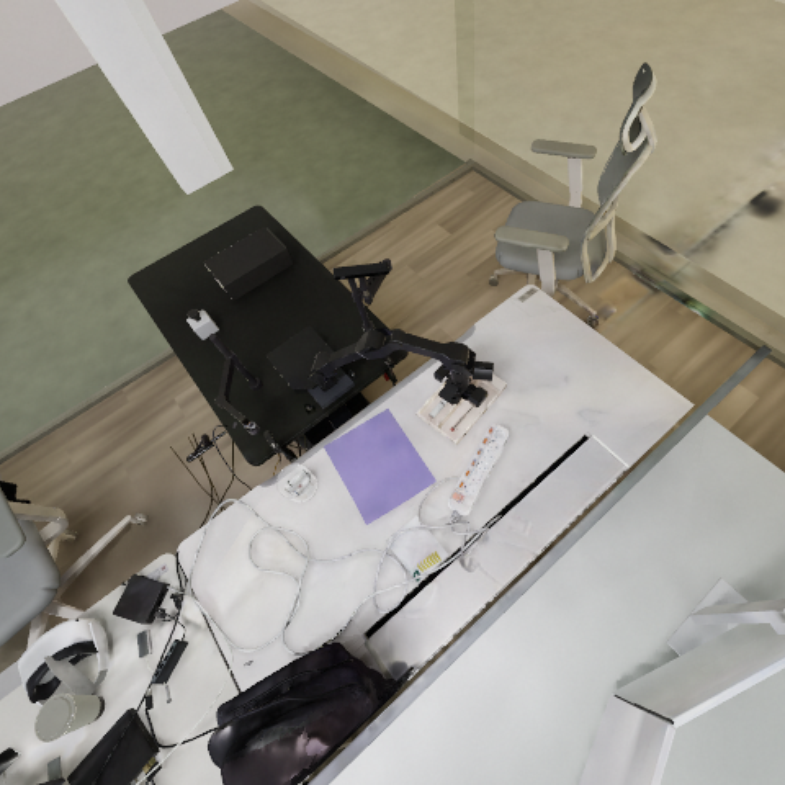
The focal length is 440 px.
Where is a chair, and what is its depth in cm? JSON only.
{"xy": [589, 236], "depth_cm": 193.6}
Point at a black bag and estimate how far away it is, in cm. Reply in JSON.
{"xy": [300, 722], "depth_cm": 77.8}
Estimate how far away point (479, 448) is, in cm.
140.0
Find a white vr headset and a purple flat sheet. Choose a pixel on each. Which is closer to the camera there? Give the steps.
White vr headset: pixel (41, 681), depth ≈ 118.9 cm
Purple flat sheet: pixel (368, 462), depth ≈ 146.1 cm
Compare the depths: 118.9 < 146.1
Answer: white vr headset
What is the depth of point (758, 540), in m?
1.240
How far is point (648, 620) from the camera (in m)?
1.173
